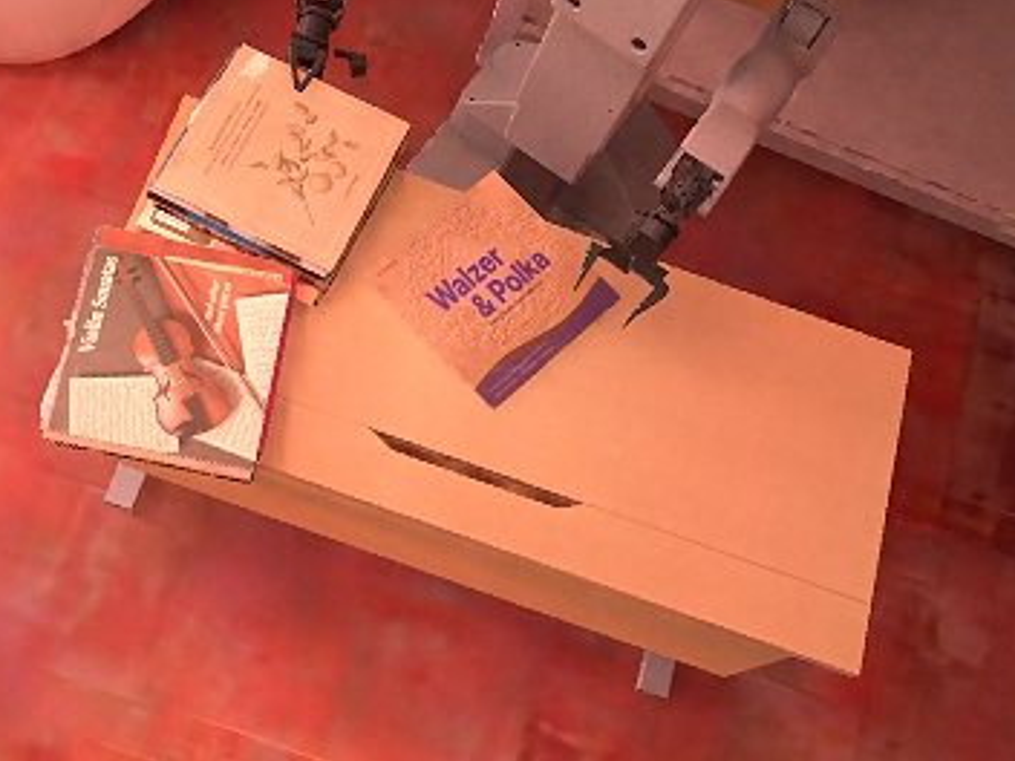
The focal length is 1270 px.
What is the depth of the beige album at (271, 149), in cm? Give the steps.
True size: about 31.2 cm
Edges: (199, 114), (369, 198)
Size in the image = sqrt((369 - 199)^2 + (198 - 114)^2) = 190 px
Distance from the camera = focal length * true size / size in the image = 1270 * 31.2 / 190 = 208.5 cm
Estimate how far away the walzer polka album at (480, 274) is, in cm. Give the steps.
True size: about 30.9 cm
Edges: (430, 221), (556, 354)
Size in the image = sqrt((556 - 430)^2 + (354 - 221)^2) = 183 px
Distance from the camera = focal length * true size / size in the image = 1270 * 30.9 / 183 = 214.4 cm
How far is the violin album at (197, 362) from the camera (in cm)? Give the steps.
True size: about 31.6 cm
Edges: (66, 336), (270, 377)
Size in the image = sqrt((270 - 66)^2 + (377 - 336)^2) = 208 px
Distance from the camera = focal length * true size / size in the image = 1270 * 31.6 / 208 = 192.9 cm
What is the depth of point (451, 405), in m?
2.029
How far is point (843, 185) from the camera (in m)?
3.182
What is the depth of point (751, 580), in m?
1.988
